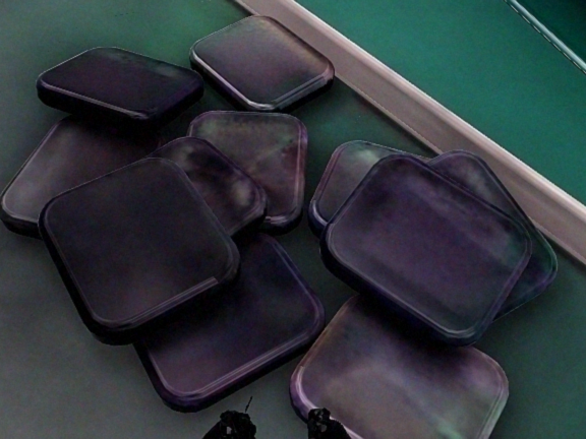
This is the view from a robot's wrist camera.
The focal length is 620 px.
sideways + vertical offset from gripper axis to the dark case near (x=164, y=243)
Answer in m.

0.031 m to the left, 0.006 m up

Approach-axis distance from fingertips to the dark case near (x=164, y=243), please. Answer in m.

0.059 m

